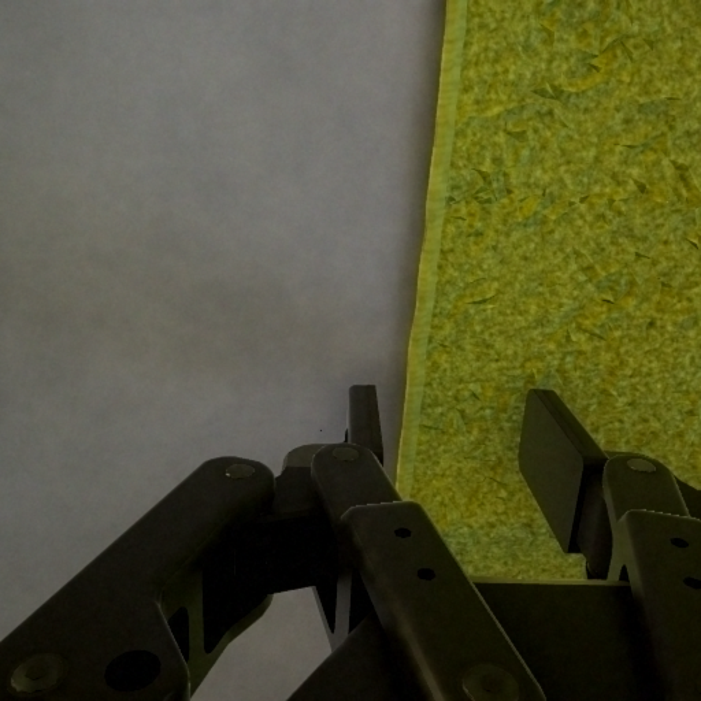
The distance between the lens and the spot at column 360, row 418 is 15 centimeters.
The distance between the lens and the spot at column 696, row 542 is 10 centimeters.
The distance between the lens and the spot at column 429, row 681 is 7 centimeters.
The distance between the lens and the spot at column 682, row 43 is 16 centimeters.
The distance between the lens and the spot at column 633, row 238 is 17 centimeters.
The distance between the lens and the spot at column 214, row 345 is 18 centimeters.
